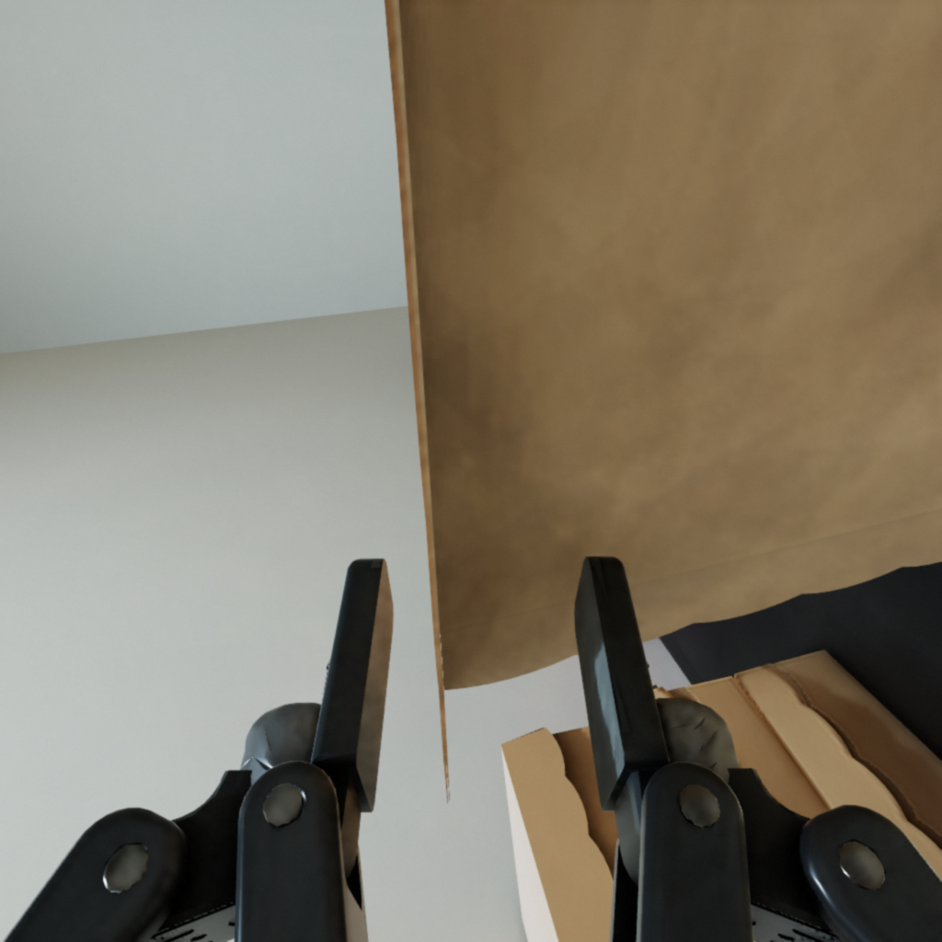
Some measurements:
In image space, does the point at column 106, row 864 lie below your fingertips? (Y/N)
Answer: Y.
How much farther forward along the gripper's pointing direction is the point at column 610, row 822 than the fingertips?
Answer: Approx. 4.4 centimeters.
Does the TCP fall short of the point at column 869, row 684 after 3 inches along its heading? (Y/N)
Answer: Y
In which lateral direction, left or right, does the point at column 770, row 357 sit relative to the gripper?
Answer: Should be right.
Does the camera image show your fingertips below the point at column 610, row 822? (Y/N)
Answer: N.
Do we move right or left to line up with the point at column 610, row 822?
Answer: Right for the point at column 610, row 822.
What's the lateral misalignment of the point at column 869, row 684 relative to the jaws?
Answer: For the point at column 869, row 684: 27.0 centimeters right.
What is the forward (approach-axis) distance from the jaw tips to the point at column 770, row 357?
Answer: Estimated 3.4 centimeters.
